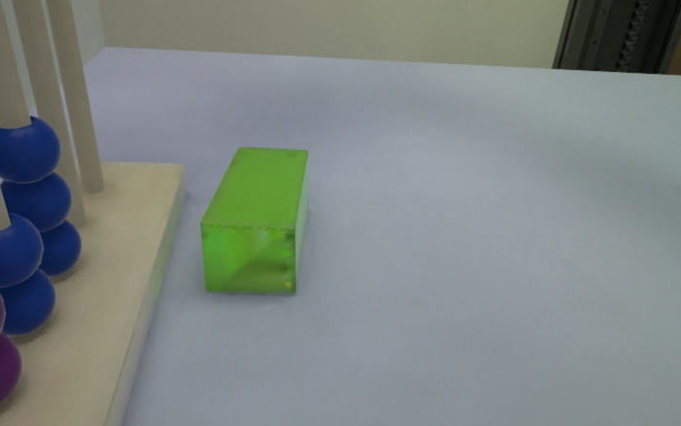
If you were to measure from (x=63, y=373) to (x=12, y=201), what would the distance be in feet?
0.165

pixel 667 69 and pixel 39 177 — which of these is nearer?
pixel 39 177

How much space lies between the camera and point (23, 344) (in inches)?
5.98

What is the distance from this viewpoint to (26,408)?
0.135 meters

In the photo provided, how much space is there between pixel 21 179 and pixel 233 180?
70 mm

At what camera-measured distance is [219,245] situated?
0.186m

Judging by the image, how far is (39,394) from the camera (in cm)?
13.8

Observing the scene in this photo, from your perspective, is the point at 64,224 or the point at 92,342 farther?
the point at 64,224

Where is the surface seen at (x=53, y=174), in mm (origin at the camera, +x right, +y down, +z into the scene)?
(-83, -11, 167)

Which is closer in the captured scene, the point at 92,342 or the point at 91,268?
the point at 92,342

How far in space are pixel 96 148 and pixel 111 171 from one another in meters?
0.024

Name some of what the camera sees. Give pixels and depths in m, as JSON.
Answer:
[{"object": "green block", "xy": [246, 230], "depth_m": 0.183}]

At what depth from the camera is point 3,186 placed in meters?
0.161

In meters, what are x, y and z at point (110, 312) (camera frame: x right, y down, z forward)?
(-0.066, 0.028, 0.165)

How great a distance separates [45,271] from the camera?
0.171m

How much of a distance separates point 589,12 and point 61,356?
31.56 inches

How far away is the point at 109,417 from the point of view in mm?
137

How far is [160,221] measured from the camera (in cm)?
20.7
